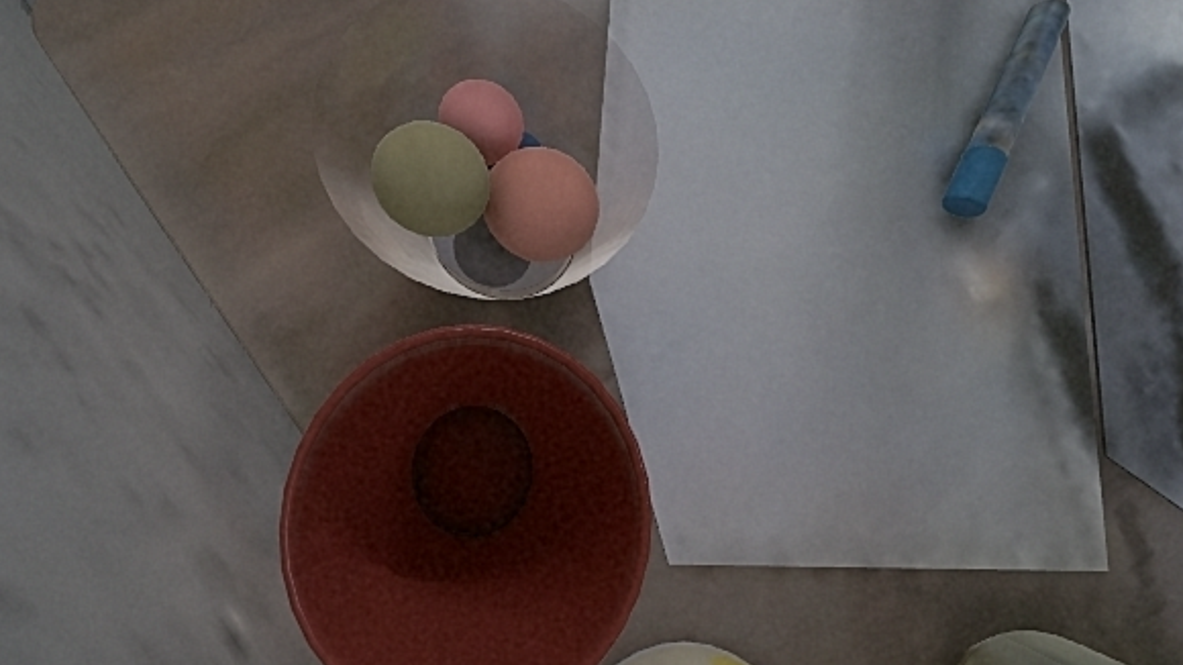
Q1. How wide is the olive green ball @ (433,160) where the fingers would close on it?
A1. roughly 0.035m

Q2. Which one is more in the foreground, the blue marker or the olive green ball @ (433,160)?
A2. the olive green ball

